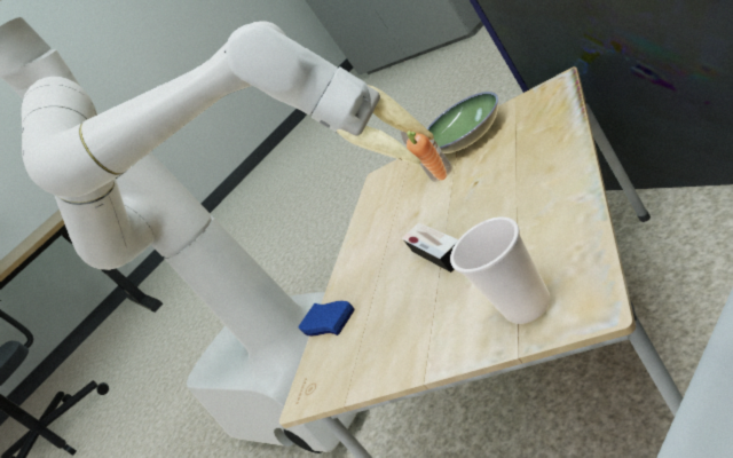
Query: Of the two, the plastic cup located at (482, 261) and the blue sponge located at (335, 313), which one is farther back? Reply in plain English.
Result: I think the blue sponge.
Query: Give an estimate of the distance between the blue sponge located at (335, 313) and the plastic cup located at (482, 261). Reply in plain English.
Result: Just about 373 mm.
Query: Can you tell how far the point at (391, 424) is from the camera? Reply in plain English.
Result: Depth: 1491 mm.
